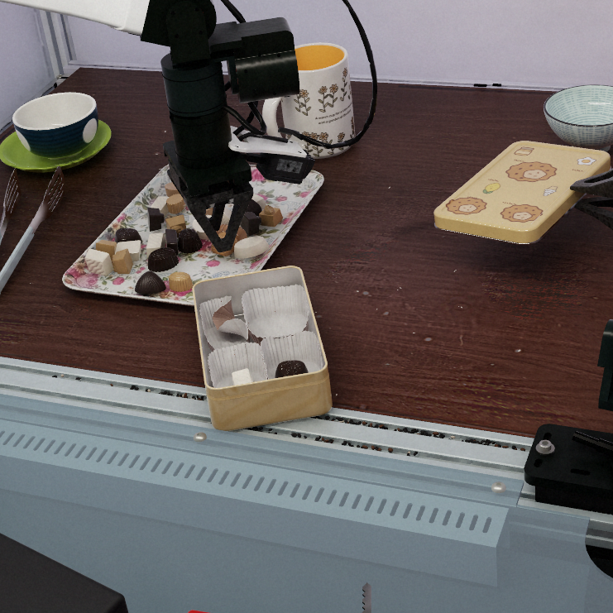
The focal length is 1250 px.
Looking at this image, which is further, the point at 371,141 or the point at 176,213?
the point at 371,141

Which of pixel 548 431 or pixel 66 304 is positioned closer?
pixel 548 431

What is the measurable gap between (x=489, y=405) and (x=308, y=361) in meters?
0.183

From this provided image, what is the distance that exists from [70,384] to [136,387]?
0.224 feet

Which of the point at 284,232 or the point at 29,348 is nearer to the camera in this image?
the point at 29,348

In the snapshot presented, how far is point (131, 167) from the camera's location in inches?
64.26

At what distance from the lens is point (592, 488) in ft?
3.333

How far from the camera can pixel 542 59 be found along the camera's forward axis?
67.69 inches

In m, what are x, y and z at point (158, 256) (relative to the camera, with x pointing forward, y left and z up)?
(1.396, 0.165, 0.055)

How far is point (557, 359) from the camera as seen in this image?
120.3 cm

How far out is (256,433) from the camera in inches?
45.56

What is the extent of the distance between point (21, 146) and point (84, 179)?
0.142m

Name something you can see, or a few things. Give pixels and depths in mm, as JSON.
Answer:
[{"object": "light blue bowl", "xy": [591, 117], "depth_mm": 1559}, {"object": "white paper cup", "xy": [280, 314], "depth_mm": 1301}, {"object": "pale yellow lid", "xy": [543, 178], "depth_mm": 1331}]

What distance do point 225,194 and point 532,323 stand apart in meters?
0.331

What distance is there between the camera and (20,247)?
57.07 inches

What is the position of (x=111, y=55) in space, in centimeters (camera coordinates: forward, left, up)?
(196.3, 30.7, 39.6)

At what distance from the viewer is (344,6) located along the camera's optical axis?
1.777 metres

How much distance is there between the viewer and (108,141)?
5.589 feet
